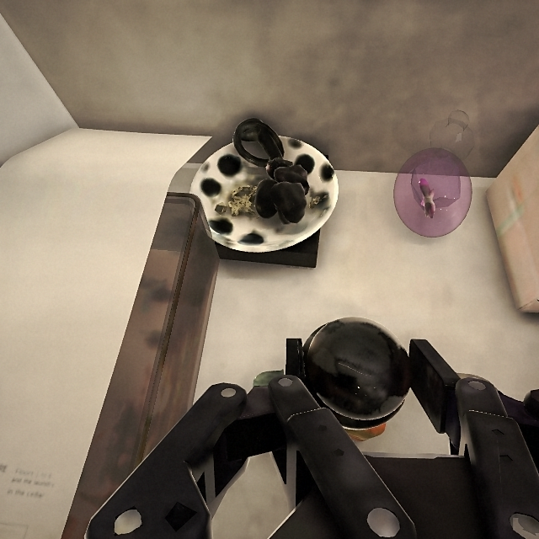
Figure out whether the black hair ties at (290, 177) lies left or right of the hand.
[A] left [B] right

[A] left

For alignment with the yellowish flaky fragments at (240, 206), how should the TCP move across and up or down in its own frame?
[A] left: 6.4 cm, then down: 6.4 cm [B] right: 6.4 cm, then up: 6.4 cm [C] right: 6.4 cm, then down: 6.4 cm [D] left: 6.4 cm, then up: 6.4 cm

[D] left: 6.4 cm, then up: 6.4 cm

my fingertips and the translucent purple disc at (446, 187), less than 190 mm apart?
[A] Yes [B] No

[A] Yes

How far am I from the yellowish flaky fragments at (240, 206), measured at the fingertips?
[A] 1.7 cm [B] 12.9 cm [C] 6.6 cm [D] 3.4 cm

[B] 12.9 cm

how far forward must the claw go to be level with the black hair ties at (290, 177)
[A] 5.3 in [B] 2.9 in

[B] 2.9 in

